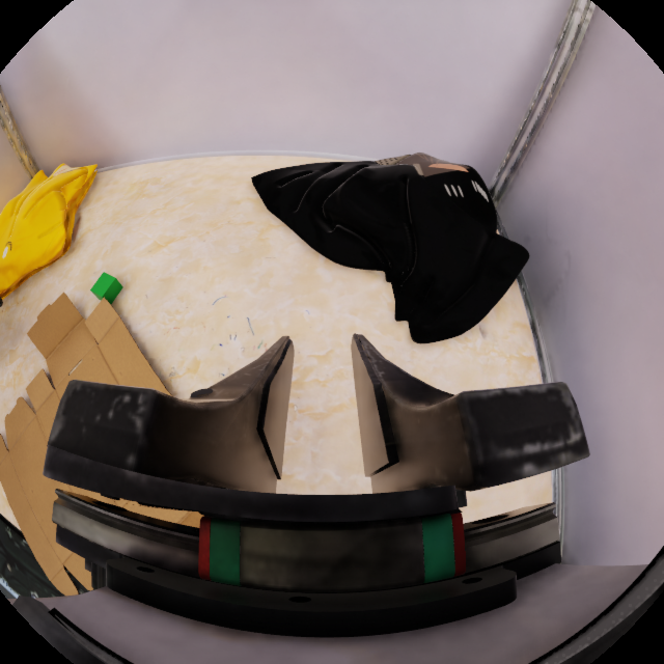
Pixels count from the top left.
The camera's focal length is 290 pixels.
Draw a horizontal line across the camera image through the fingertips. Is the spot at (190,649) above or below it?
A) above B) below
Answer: B
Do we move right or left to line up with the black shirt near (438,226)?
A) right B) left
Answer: A
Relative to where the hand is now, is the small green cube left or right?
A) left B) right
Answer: A
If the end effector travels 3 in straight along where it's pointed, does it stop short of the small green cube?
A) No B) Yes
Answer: B
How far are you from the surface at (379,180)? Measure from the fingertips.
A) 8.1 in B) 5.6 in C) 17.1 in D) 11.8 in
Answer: D
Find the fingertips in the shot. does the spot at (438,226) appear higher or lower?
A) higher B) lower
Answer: A
